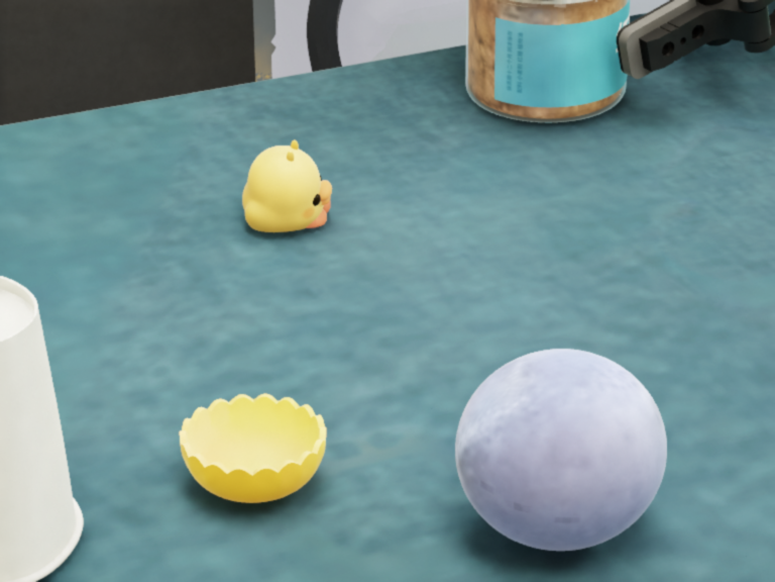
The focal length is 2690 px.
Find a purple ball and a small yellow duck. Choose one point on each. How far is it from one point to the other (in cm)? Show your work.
Purple ball: at (526, 434), depth ~ 79.7 cm
Small yellow duck: at (285, 203), depth ~ 101.2 cm
Offset in the image plane ~ 11.0 cm
Depth offset = 101.2 - 79.7 = 21.5 cm
Distance = sqrt(offset in the image plane**2 + depth offset**2) = sqrt(11.0**2 + 21.5**2) = 24.2 cm
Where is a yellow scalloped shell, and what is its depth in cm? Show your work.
Position in the image: (224, 441)
Opposite edges: (180, 448), (324, 448)
Apparent span = 324 - 180 = 144 px
Physical span ~ 4.5 cm
Distance from the camera = focal length * physical span / apparent span = 2690 * 4.5 / 144 = 84.1 cm
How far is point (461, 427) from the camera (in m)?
0.817
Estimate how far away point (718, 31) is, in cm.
109.6
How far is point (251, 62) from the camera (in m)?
1.322
